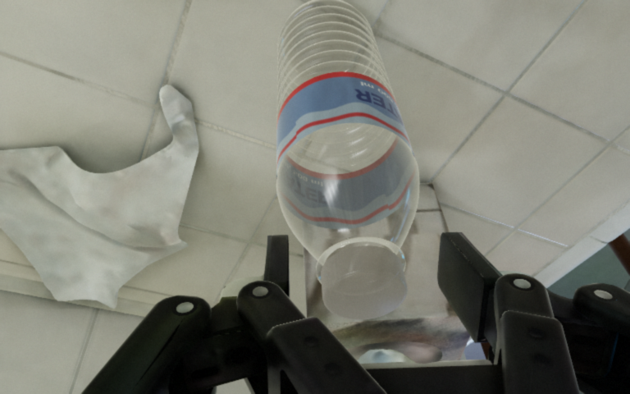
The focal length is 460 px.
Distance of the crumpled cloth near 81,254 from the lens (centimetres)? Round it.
around 41cm
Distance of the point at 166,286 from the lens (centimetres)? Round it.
around 47cm
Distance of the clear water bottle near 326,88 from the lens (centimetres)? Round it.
around 20cm
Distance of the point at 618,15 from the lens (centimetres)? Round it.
around 30cm
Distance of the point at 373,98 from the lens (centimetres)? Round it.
around 19cm
